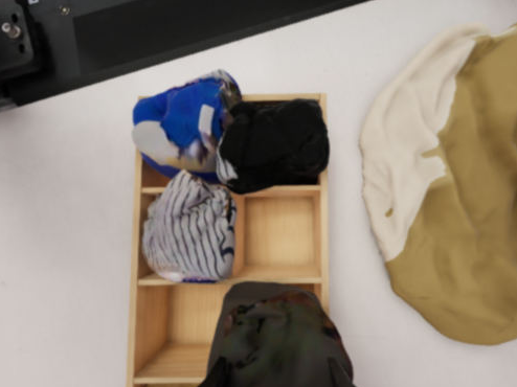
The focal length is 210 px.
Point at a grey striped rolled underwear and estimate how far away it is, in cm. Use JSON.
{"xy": [197, 244], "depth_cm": 15.5}
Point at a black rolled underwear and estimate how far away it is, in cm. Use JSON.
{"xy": [259, 131], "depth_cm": 15.5}
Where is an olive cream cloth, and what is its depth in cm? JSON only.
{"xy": [512, 163], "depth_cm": 19.2}
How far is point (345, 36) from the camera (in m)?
0.23
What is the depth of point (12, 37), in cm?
21.5
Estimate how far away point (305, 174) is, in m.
0.17
